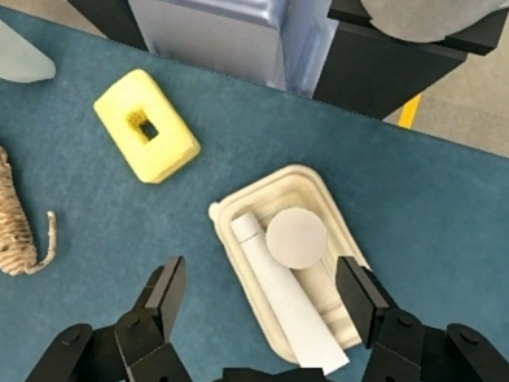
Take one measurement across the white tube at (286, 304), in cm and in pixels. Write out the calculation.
Actual span ≈ 14.7 cm
Opposite edges: (245, 239), (330, 371)
Span in pixels = sqrt((330 - 245)^2 + (371 - 239)^2) = 157 px
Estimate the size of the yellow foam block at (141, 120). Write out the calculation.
Actual span ≈ 11.5 cm
Opposite edges: (115, 83), (176, 170)
Span in pixels = sqrt((176 - 115)^2 + (170 - 83)^2) = 106 px
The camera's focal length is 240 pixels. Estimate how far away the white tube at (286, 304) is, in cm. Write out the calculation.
Distance from the camera = focal length * actual span / span in pixels = 240 * 14.7 / 157 = 22.5 cm
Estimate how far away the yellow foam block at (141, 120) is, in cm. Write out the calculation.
Distance from the camera = focal length * actual span / span in pixels = 240 * 11.5 / 106 = 26.0 cm
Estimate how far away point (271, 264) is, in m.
0.230
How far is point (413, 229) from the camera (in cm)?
24.4
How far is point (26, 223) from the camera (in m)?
0.295
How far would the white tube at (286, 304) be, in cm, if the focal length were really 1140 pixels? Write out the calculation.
Distance from the camera = focal length * actual span / span in pixels = 1140 * 14.7 / 157 = 106.7 cm
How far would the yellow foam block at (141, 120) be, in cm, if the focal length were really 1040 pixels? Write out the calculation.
Distance from the camera = focal length * actual span / span in pixels = 1040 * 11.5 / 106 = 112.8 cm
